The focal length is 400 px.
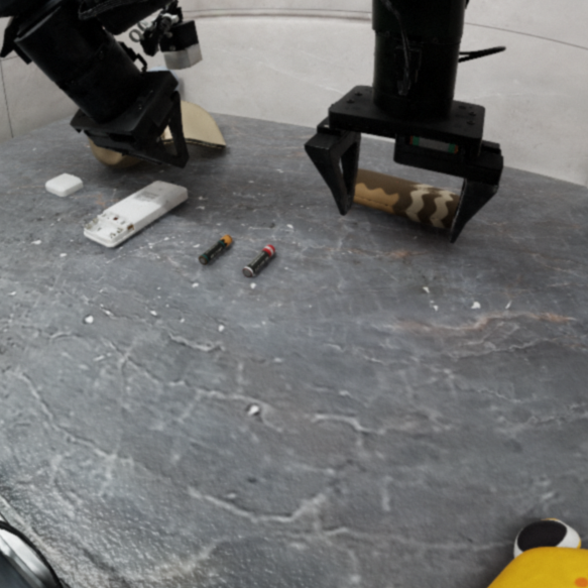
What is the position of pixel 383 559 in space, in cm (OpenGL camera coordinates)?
(4.5, -14.2, -17.6)

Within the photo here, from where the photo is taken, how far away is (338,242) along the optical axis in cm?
40.1

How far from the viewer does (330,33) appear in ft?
1.980

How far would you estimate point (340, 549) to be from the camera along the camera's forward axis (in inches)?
7.18

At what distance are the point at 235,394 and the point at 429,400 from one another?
0.128 m

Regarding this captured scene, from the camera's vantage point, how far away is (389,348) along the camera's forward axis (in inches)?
11.54

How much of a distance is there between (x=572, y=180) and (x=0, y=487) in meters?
0.829

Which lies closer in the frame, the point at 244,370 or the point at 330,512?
the point at 330,512

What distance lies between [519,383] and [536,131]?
508mm

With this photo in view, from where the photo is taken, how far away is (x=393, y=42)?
191 millimetres

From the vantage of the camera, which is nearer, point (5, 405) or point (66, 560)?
point (66, 560)

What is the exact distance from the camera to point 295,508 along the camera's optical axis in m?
0.201

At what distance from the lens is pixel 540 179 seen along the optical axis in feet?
1.786

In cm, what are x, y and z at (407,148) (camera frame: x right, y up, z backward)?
(7.2, 8.8, -22.8)

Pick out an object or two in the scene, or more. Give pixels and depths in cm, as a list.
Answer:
- white remote control (105, 232): 39.2 cm

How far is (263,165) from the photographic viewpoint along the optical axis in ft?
1.804

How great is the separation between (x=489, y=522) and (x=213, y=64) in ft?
2.884

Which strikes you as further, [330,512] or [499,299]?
[499,299]
